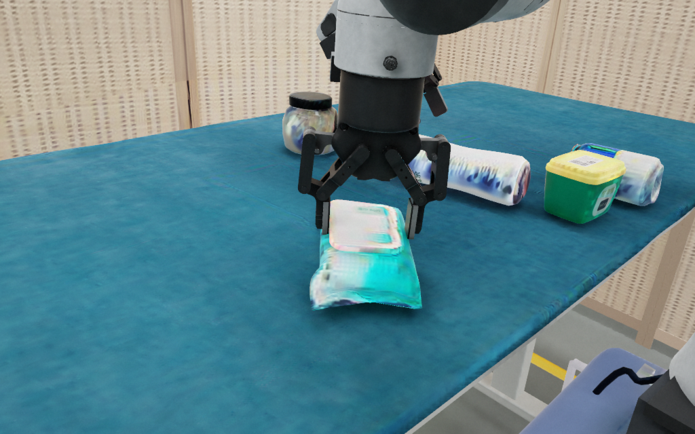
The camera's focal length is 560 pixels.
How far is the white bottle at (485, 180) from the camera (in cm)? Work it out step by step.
Real size: about 6.2 cm
Opposite edges: (483, 197), (491, 151)
Size in the image = sqrt((491 - 483)^2 + (197 - 151)^2) = 47 px
Distance from the camera = focal length * real size / size in the image = 560 * 6.2 / 47 = 73.9 cm
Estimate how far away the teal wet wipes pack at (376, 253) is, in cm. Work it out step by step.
Real size: about 8.6 cm
Opposite edges: (319, 255), (411, 253)
Size in the image = sqrt((411 - 319)^2 + (255 - 253)^2) = 92 px
Distance from the camera = focal length * real size / size in the image = 560 * 8.6 / 92 = 52.3 cm
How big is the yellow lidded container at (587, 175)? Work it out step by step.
Real size: about 9.5 cm
Opposite edges: (545, 176), (614, 196)
Size in the image = sqrt((614 - 545)^2 + (196 - 176)^2) = 72 px
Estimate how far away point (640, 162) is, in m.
0.735
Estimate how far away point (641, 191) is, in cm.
73.0
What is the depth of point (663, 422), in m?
0.388
